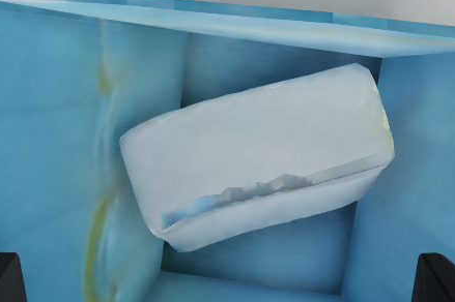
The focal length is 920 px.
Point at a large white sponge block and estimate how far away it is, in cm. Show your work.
Location: (179, 164)
Opposite edges: (134, 194), (387, 120)
Size in the image = sqrt((387 - 134)**2 + (194 - 120)**2) = 264 px
True size ~ 4.6 cm
Depth = focal length * true size / size in the image = 920 * 4.6 / 264 = 16.0 cm
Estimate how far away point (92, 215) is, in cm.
16.8
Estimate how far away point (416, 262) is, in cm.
16.9
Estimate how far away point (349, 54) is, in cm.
19.6
